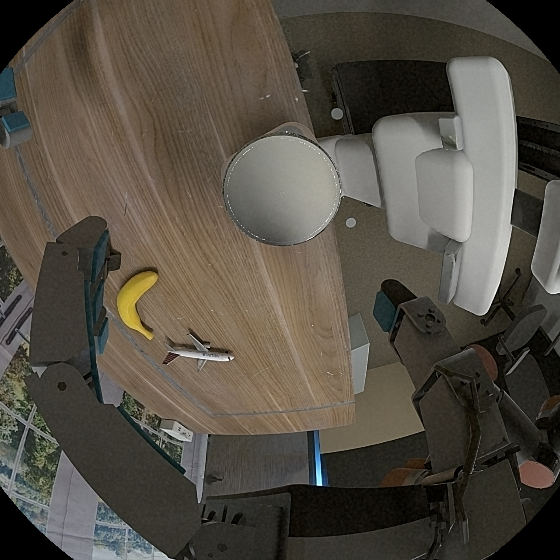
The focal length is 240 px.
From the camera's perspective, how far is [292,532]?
0.041 meters

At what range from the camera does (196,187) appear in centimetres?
27.8

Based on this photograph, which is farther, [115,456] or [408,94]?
[408,94]

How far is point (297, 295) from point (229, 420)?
0.593 meters

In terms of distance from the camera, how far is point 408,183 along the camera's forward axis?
42.5 centimetres

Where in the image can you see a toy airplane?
(200, 353)

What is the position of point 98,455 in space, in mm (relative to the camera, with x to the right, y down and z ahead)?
(-45, 44, 36)

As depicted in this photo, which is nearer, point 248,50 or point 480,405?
point 480,405

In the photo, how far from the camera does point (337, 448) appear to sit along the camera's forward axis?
5.020 feet

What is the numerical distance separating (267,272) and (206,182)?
0.156 m

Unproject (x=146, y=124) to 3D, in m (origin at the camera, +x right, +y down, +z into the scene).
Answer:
(-0.167, -0.195, 0.223)

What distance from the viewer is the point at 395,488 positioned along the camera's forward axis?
0.063 meters

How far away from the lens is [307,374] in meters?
0.518

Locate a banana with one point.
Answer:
[138, 283]

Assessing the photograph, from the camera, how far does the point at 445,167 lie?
1.043ft

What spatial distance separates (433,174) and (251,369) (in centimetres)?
55.1

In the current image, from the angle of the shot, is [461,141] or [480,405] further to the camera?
[461,141]

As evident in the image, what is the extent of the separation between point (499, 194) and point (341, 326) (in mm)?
374

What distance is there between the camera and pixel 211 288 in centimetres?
37.3
